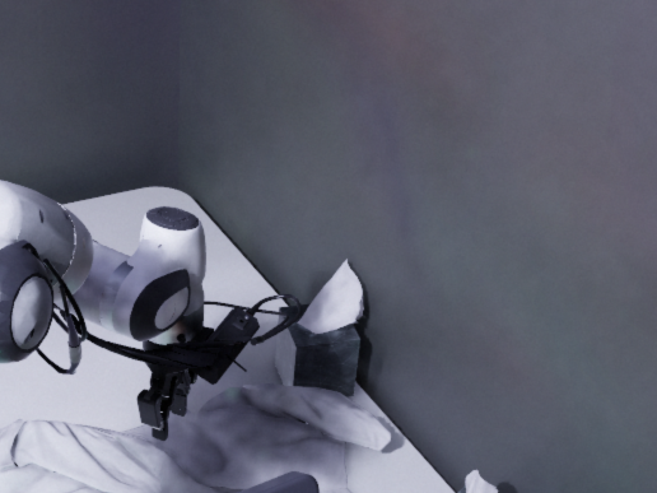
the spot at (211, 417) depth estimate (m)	1.90
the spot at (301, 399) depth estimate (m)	1.92
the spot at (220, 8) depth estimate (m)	2.29
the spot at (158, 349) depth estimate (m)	1.56
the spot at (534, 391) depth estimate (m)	1.67
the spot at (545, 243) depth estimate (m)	1.58
